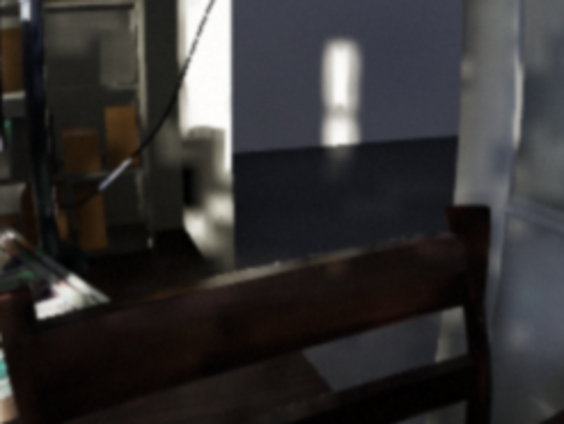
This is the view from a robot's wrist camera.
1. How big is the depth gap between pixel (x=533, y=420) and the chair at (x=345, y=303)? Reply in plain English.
The depth of pixel (x=533, y=420) exceeds that of the chair at (x=345, y=303) by 0.266 m.
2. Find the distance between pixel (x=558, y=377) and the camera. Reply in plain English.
Along the camera's viewing axis, pixel (x=558, y=377) is 0.644 m out.
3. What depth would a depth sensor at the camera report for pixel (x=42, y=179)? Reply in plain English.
Pixel (x=42, y=179) appears at a camera distance of 0.726 m.
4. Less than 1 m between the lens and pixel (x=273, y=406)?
No.
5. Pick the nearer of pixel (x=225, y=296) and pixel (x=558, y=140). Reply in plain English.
Looking at pixel (x=225, y=296) and pixel (x=558, y=140), what sits nearer the lens is pixel (x=225, y=296).
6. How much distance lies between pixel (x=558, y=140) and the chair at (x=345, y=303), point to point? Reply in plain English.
As the crow flies, pixel (x=558, y=140) to the chair at (x=345, y=303) is 0.399 m.
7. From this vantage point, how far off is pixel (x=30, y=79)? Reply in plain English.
From the lens, pixel (x=30, y=79) is about 0.676 m away.
